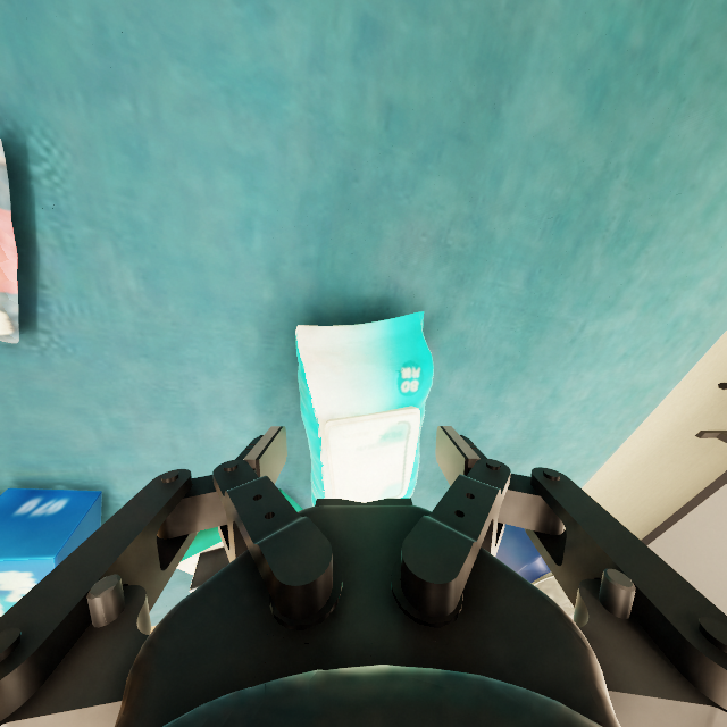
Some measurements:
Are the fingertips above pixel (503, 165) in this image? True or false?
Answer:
false
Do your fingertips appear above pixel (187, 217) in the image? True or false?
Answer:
false
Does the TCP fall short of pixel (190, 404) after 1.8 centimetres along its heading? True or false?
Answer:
true
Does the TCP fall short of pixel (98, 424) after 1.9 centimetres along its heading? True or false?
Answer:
true
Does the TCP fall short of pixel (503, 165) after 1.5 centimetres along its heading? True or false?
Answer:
true
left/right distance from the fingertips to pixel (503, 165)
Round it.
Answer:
right: 4 inches
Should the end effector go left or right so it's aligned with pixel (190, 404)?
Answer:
left
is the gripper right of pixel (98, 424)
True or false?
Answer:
true
